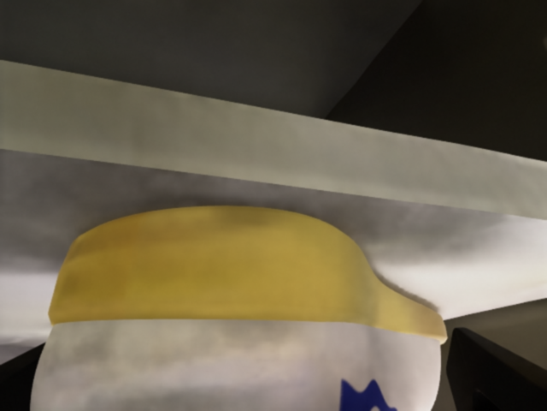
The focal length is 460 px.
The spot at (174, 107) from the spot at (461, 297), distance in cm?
15.1 centimeters
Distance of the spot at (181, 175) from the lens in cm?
7.2 centimeters
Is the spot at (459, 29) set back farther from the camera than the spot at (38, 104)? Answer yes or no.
yes
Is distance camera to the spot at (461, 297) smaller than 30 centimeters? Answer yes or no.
yes
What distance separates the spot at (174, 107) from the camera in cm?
7.4 centimeters
